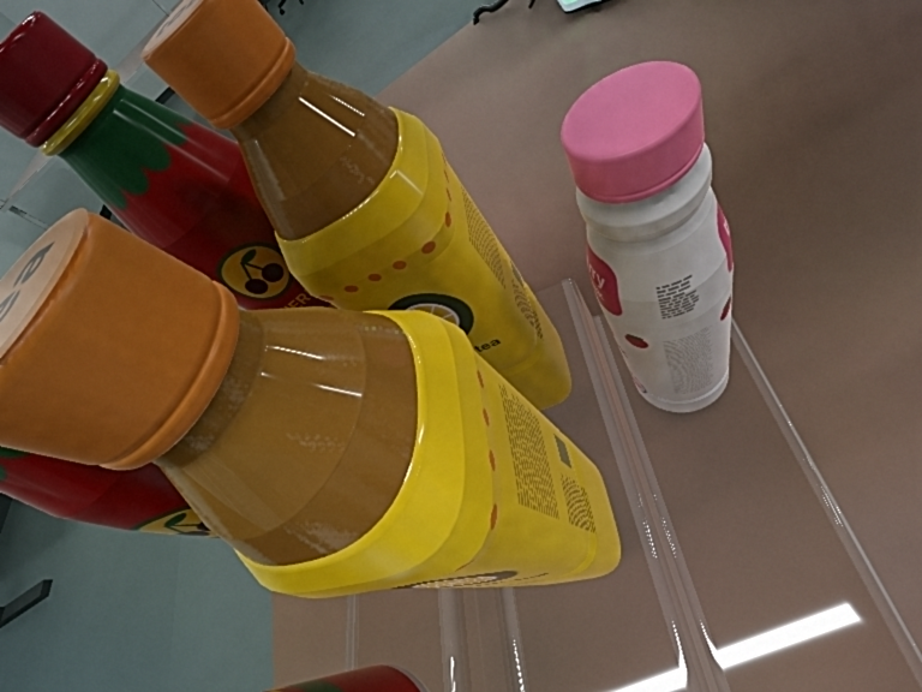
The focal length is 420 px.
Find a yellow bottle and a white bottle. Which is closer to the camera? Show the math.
Yellow bottle: at (343, 476), depth ≈ 6.8 cm
White bottle: at (654, 294), depth ≈ 16.1 cm
Comparison: 6.8 < 16.1
Closer: yellow bottle
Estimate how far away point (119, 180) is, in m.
0.14
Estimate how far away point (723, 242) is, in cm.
15.4
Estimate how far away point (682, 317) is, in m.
0.17
